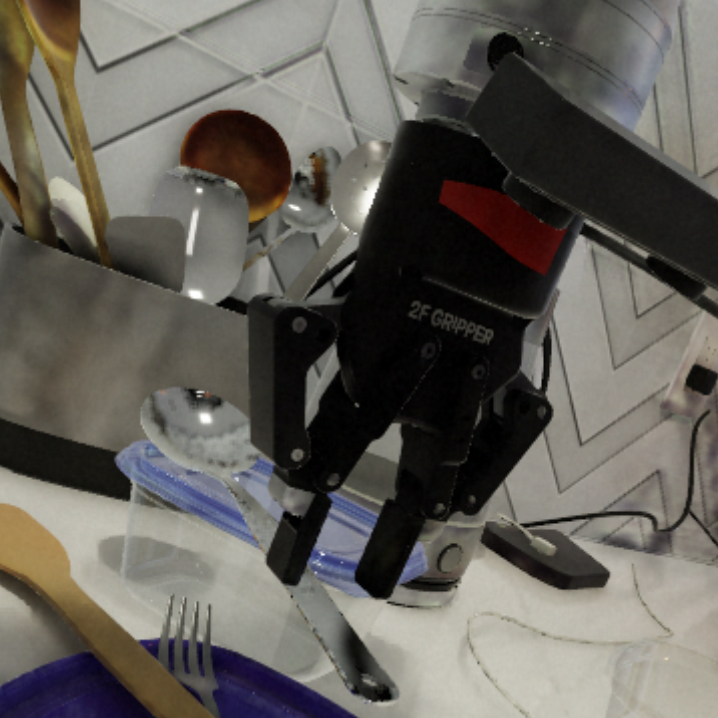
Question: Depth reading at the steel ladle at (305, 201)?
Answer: Maybe 75.7 centimeters.

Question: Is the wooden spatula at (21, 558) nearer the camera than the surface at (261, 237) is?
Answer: yes

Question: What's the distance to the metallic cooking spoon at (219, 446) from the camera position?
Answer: Estimated at 51.3 centimeters.

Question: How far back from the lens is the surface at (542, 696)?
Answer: I'd estimate 53.9 centimeters.

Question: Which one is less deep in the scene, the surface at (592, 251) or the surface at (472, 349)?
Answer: That's the surface at (472, 349).

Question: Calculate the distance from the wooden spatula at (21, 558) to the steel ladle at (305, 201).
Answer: The distance is about 39.6 centimeters.

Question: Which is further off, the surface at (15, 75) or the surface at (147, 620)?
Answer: It would be the surface at (15, 75).

